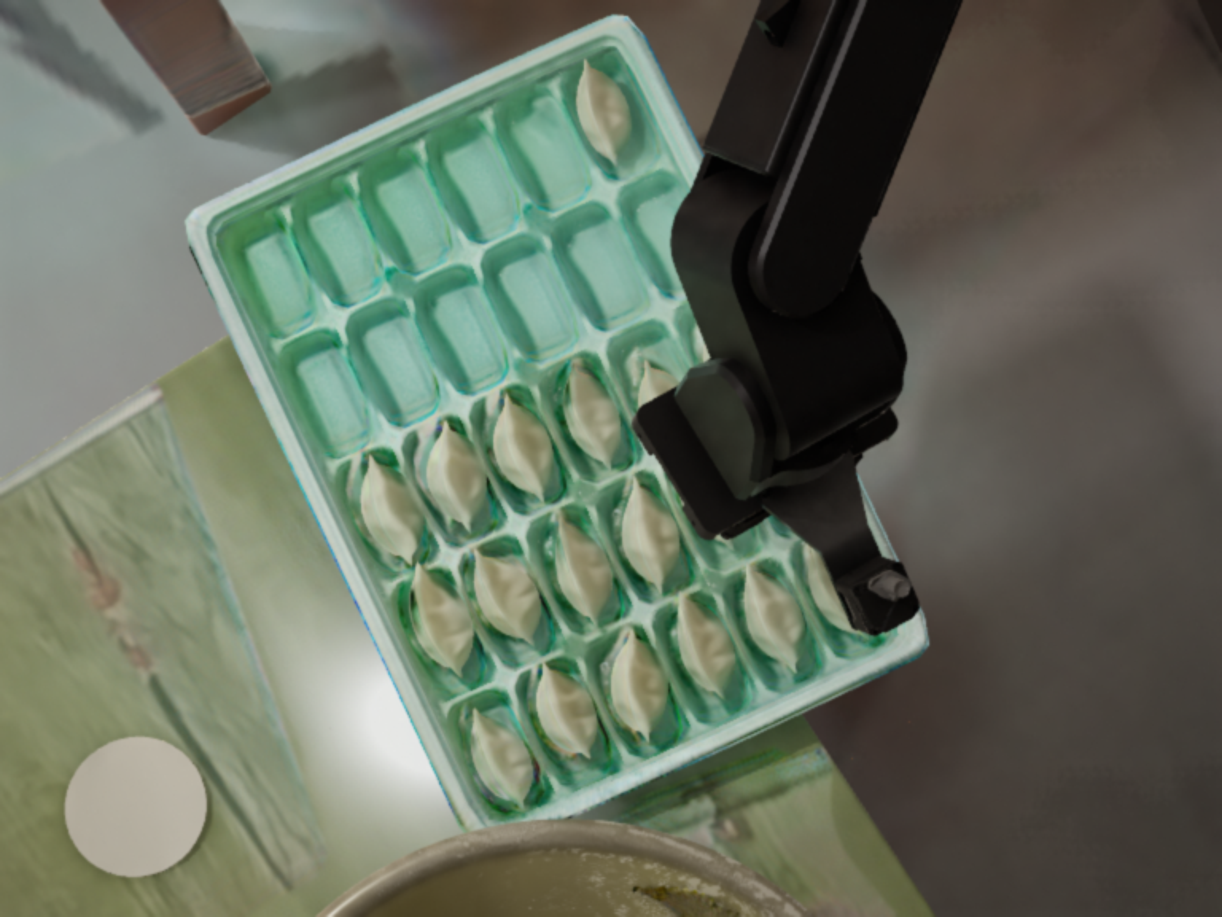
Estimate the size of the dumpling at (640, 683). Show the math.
Real size ~ 3.6 cm
Edges: (622, 721), (657, 651)
Size in pixels = sqrt((657 - 622)**2 + (721 - 651)**2) = 78 px
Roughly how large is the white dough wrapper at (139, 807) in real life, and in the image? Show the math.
Real size ~ 6.6 cm
Edges: (65, 807), (206, 807)
Size in pixels = 206 - 65 = 141 px
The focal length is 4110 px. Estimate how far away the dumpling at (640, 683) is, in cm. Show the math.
Distance from the camera = focal length * real size / size in pixels = 4110 * 3.6 / 78 = 189.7 cm
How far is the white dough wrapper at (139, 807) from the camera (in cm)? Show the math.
Distance from the camera = focal length * real size / size in pixels = 4110 * 6.6 / 141 = 192.4 cm
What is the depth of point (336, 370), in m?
1.945
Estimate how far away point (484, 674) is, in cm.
191.3
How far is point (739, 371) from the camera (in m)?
1.693
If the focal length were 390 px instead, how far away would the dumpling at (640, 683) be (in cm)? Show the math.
Distance from the camera = focal length * real size / size in pixels = 390 * 3.6 / 78 = 18.0 cm
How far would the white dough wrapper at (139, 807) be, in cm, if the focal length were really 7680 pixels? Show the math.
Distance from the camera = focal length * real size / size in pixels = 7680 * 6.6 / 141 = 359.5 cm
